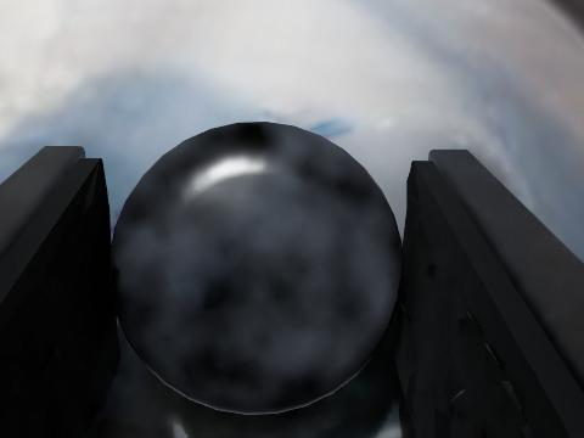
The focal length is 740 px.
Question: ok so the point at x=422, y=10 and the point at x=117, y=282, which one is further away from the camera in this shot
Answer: the point at x=422, y=10

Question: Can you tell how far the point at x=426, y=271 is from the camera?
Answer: 7 cm

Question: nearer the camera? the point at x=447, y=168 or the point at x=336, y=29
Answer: the point at x=447, y=168

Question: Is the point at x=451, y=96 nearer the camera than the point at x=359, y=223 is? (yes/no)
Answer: no

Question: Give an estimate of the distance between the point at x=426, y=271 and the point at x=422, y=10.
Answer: 4 cm

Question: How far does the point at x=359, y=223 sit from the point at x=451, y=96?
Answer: 3 cm

